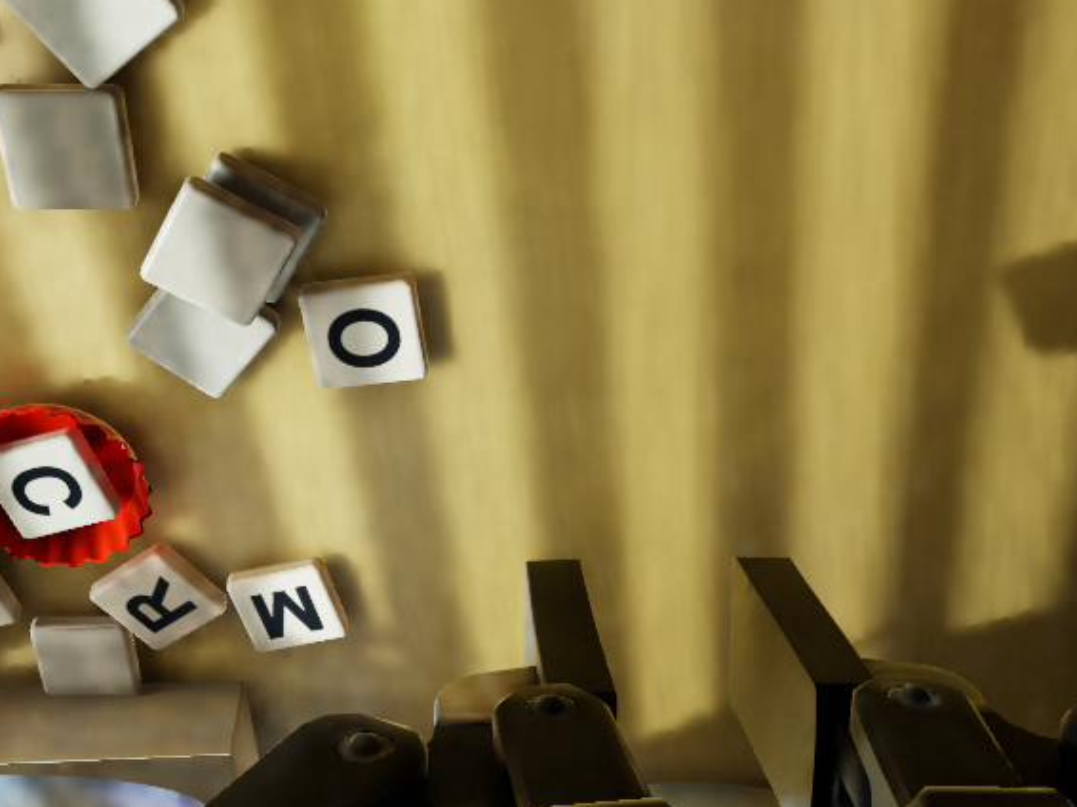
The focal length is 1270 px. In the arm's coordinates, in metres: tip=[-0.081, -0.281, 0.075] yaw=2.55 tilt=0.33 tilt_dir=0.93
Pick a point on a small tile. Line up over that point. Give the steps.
Small tile: pixel (290, 592)
Going straight down, the gripper lands at: (609, 386)
Gap right in the picture ≈ -0.058 m
Gap up in the picture ≈ -0.043 m
Picture right, in the arm's axes = (cos(yaw), sin(yaw)) = (cos(2.55), sin(2.55)) = (-0.830, 0.558)
Picture up, in the arm's axes = (-sin(yaw), cos(yaw)) = (-0.558, -0.830)
Move = gap right * picture right + gap up * picture up = -0.058 * (-0.830, 0.558) + (-0.043) * (-0.558, -0.830) = (0.072, 0.003) m
Goal = tip + move = (-0.081, -0.281) + (0.072, 0.003) = (-0.009, -0.278) m
Length of the move = sqrt(0.072^2 + 0.003^2) = 0.072 m
Already lined up (within 0.02 m)? 0.072 >= 0.02, so no
